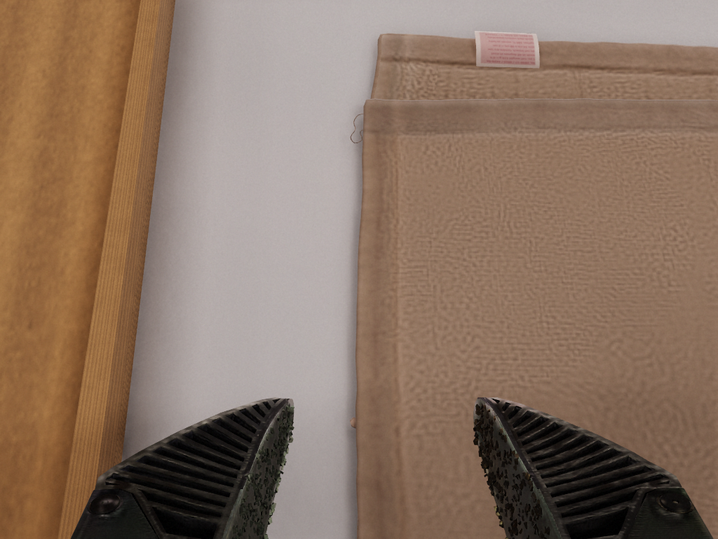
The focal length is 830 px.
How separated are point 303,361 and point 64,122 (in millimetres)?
140

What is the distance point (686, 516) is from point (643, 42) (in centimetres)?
28.5

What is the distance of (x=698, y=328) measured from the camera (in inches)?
11.12

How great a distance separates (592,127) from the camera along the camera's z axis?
33.6 cm

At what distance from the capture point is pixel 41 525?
9.28 inches

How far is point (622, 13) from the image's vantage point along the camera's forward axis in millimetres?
386

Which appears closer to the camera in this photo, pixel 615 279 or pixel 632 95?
pixel 615 279

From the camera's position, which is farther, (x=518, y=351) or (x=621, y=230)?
(x=621, y=230)

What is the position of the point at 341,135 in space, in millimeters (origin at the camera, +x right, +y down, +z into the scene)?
(-7, -55, 336)

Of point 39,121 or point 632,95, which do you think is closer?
point 39,121

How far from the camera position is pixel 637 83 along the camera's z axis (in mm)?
353

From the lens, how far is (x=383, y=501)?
246 millimetres

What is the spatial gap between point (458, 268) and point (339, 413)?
0.225 feet

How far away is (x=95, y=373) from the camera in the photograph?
245mm

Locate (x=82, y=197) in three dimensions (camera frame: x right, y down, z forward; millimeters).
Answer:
(-102, -26, 304)

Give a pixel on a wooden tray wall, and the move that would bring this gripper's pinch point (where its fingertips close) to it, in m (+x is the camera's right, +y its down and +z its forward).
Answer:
(104,408), offset (-0.079, 0.006, 0.040)

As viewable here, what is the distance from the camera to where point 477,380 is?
0.269 metres

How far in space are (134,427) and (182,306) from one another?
46 mm
